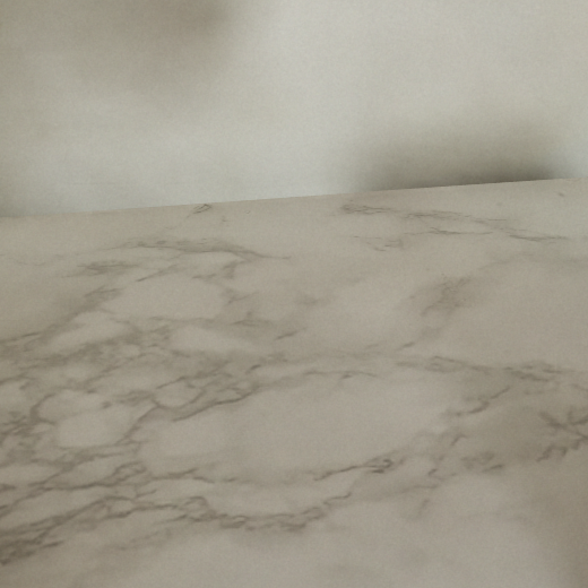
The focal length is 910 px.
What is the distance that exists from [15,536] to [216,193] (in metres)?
0.269

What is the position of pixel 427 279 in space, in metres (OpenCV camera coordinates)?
(0.068, -0.007, 0.461)

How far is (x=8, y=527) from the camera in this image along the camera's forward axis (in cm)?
32.2

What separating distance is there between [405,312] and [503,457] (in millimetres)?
106

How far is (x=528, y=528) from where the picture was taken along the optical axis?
31.7cm

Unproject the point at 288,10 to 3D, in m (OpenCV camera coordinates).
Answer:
(-0.003, -0.151, 0.489)

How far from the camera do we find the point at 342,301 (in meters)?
0.445

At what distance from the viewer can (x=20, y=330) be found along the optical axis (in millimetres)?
429

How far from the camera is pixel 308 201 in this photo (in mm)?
540

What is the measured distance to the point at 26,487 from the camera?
33.9 cm

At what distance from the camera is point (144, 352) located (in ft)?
1.352

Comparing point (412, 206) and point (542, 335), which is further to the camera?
point (412, 206)

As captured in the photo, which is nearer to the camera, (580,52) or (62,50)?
(62,50)

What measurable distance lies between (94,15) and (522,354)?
0.278 meters

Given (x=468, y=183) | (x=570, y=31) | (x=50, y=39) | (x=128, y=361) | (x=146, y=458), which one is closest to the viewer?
(x=146, y=458)

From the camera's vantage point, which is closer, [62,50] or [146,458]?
[146,458]

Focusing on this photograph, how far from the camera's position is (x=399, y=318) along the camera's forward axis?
43.2cm

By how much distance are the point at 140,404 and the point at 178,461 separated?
0.133 ft

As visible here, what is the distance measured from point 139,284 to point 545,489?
22.7 cm

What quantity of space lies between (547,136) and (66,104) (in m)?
0.279

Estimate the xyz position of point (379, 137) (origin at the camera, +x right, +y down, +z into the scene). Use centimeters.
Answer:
(5.0, -9.1, 53.3)

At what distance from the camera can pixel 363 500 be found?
33.0 centimetres

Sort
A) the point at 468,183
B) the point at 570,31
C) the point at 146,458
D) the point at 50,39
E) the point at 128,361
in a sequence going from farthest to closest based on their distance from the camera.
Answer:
the point at 468,183
the point at 570,31
the point at 50,39
the point at 128,361
the point at 146,458
